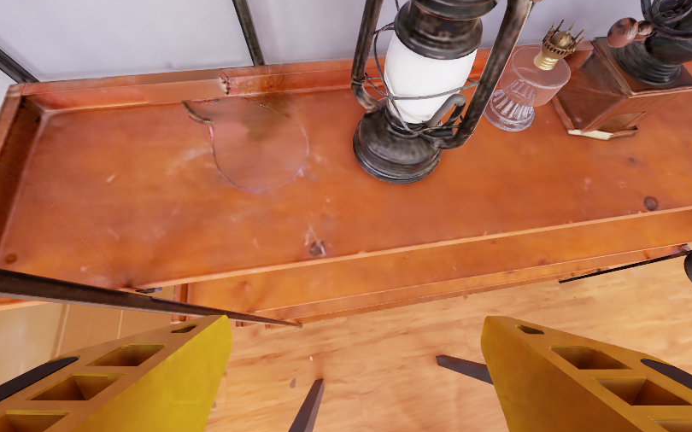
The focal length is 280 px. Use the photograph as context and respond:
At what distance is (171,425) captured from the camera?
69mm

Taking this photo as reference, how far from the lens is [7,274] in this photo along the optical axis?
7.32 inches

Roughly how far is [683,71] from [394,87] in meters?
0.356

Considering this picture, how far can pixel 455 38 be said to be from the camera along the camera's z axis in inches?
7.89

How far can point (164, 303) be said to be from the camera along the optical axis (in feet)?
1.129

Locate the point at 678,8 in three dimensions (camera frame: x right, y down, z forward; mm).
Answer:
(320, -200, 255)

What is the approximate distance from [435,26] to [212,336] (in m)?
0.227

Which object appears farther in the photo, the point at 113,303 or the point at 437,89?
the point at 113,303

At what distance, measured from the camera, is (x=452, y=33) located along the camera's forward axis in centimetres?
19.7

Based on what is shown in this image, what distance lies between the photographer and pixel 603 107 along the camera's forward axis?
13.09 inches

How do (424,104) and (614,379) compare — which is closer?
(614,379)

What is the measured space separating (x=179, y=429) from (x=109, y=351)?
25 millimetres

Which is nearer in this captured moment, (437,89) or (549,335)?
(549,335)

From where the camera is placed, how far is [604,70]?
0.324 meters

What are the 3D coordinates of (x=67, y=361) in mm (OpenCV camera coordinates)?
(-61, 32, 66)

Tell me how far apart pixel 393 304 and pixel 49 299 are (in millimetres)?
1369

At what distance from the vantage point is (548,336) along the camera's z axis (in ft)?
0.241
